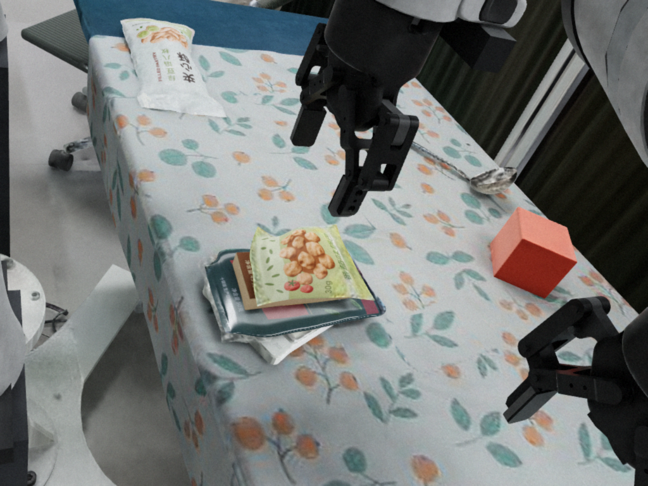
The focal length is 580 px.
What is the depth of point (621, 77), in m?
0.20
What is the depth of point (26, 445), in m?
0.42
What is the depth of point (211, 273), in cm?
55.4
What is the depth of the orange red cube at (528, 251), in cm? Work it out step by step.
Actual size ≈ 10.7 cm
Opposite edges: (495, 237), (570, 269)
Size in the image = √((570 - 495)² + (269 - 237)²) = 82 px
Distance = focal length × actual size / size in the image = 580 × 10.7 / 82 = 75.7 cm
